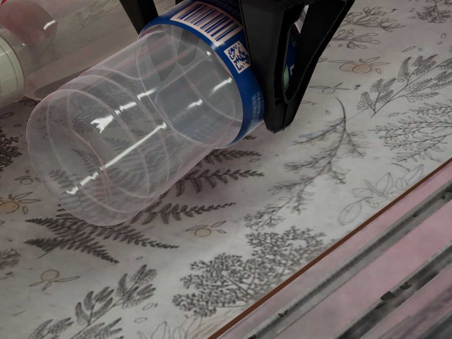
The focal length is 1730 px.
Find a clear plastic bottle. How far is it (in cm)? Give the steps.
Position in the image: (145, 105)
Edge pixels: (113, 54), (193, 166)
Size in pixels = √((193 - 113)² + (166 - 54)²) = 138 px
True size ≈ 5.9 cm
Depth = focal length × true size / size in pixels = 1730 × 5.9 / 138 = 74.0 cm
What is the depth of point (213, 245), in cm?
78.6
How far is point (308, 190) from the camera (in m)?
0.82
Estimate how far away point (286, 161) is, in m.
0.85
